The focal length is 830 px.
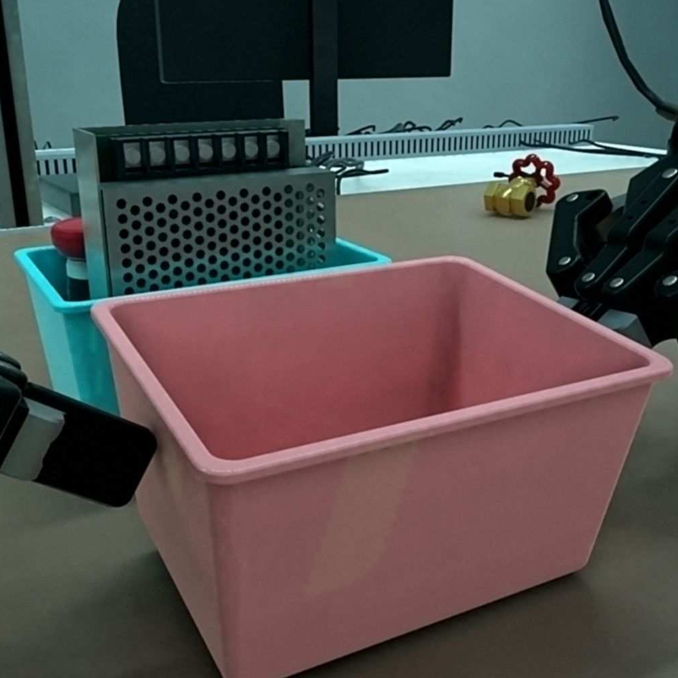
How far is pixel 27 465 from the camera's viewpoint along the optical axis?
0.637ft

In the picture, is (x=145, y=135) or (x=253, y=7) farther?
(x=253, y=7)

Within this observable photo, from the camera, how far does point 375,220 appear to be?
0.854m

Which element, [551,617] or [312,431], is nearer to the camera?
[551,617]

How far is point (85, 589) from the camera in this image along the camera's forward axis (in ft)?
0.875

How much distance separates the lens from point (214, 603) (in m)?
0.205

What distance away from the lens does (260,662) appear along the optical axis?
0.211 m

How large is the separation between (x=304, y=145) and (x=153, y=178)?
71 mm

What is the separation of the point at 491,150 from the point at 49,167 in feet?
2.604

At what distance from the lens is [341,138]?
1.403 m

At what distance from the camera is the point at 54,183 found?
977 millimetres

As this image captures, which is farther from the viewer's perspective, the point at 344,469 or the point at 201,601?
the point at 201,601

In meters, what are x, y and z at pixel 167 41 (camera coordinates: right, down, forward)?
(-0.290, -0.503, 1.406)

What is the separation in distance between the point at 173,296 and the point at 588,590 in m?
0.162

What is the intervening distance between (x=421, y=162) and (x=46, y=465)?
1.262m

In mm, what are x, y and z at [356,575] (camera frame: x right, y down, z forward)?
(4, 61, 213)

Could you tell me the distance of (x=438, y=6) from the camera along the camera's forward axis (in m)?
1.630
